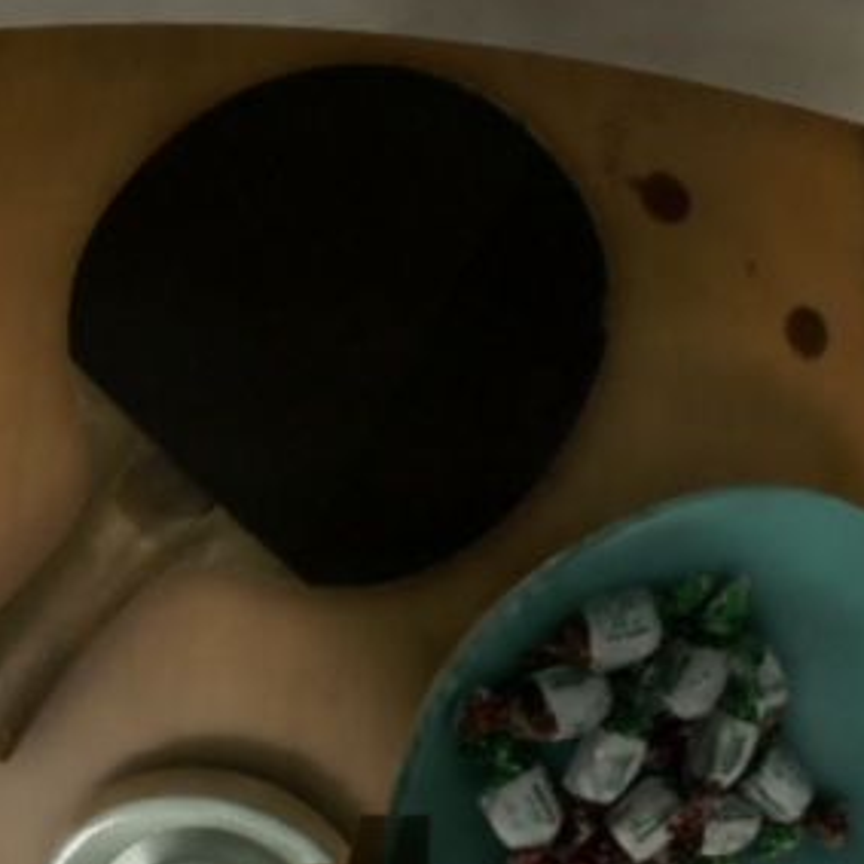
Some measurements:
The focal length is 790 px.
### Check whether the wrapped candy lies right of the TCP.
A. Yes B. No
A

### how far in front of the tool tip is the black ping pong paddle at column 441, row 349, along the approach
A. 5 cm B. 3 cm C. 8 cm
A

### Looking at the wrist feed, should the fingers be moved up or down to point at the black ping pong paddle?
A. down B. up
B

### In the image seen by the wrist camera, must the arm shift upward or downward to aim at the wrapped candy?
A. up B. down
A

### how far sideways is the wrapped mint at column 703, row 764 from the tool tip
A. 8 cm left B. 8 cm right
B

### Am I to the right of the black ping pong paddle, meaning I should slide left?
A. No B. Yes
A

